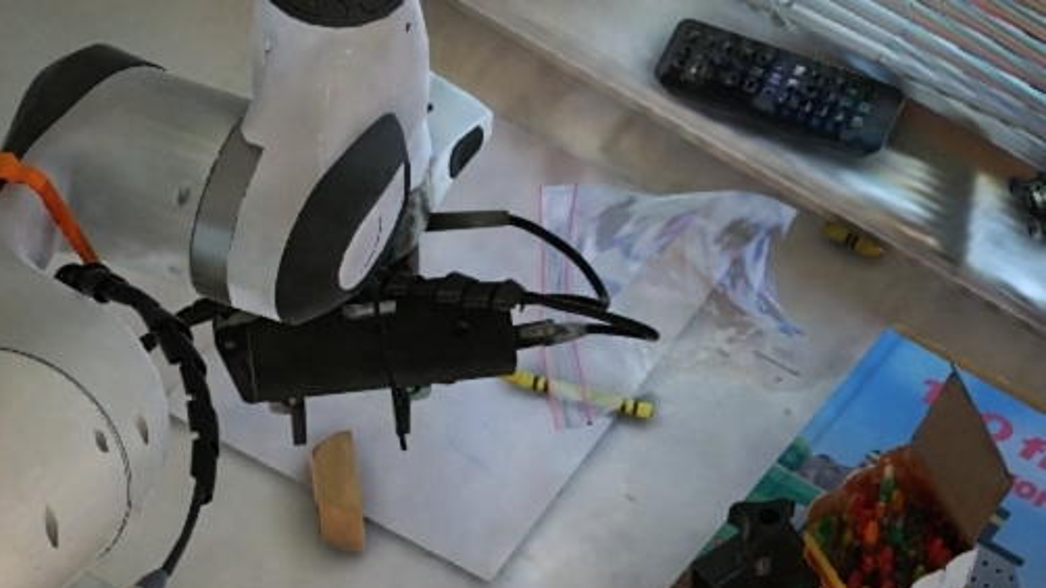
What's the biggest dimension of the remote control? Give it in metres.
Answer: 0.14
How much distance separates the camera from the remote control? Give it in metres.
Answer: 2.61
